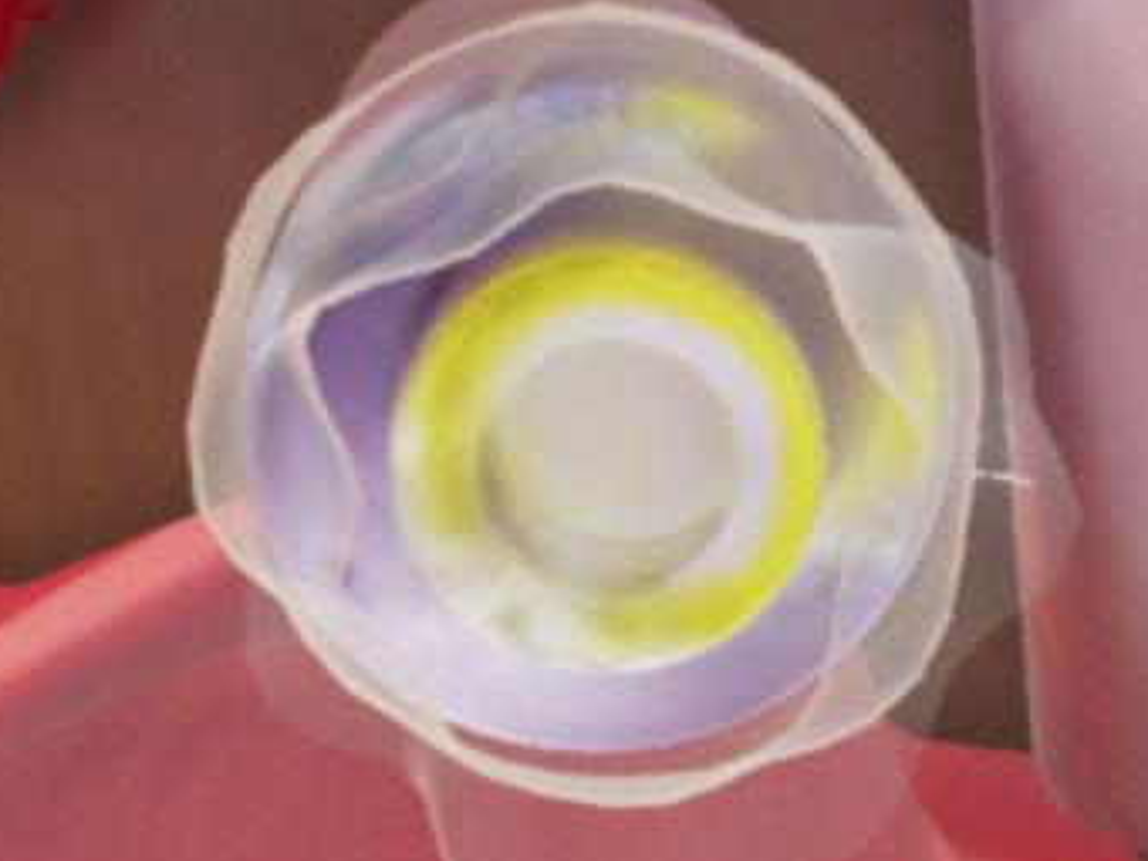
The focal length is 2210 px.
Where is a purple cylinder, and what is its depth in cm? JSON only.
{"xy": [741, 518], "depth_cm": 13.2}
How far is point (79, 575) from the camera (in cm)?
24.9
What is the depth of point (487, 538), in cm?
13.2
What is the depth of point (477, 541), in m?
0.132
